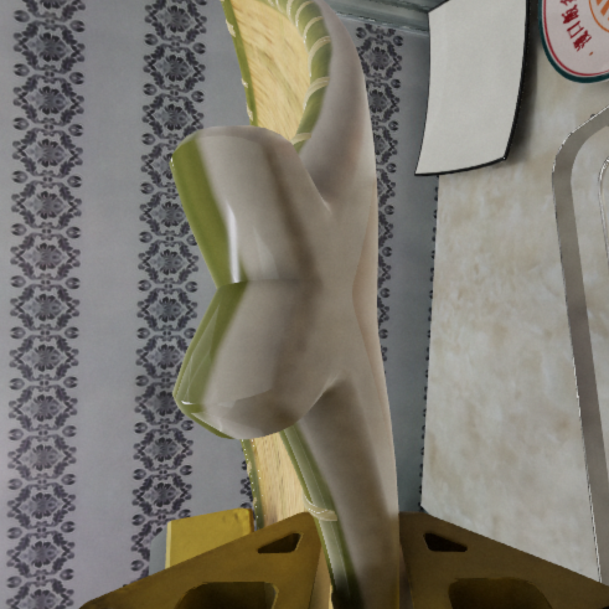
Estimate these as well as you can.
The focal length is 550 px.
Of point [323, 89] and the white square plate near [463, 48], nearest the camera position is point [323, 89].
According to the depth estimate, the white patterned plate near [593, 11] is 424 mm from the camera.
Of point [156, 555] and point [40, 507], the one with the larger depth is point [40, 507].
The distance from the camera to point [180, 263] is 725 mm.
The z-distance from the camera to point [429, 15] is 691 mm.
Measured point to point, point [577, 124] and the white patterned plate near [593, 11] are 89 mm apart.
